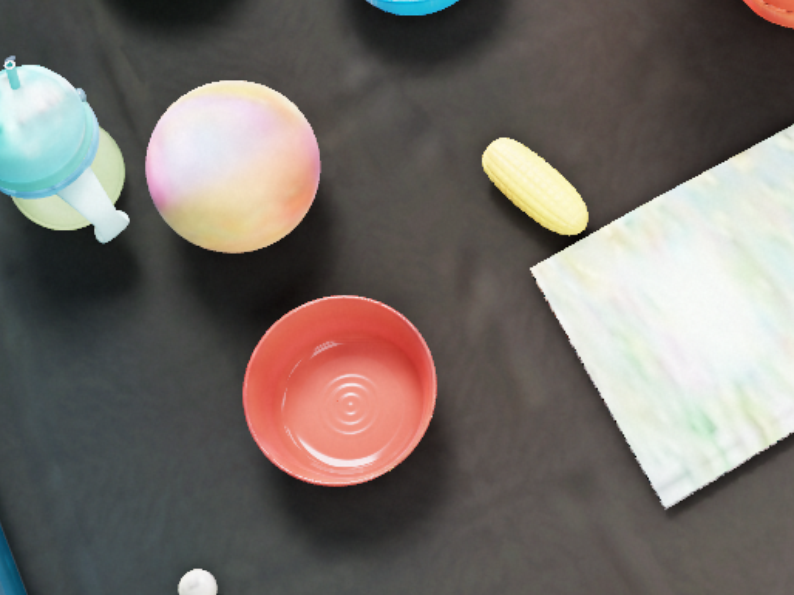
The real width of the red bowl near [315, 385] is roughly five inches.
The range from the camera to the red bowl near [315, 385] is forty-one inches.
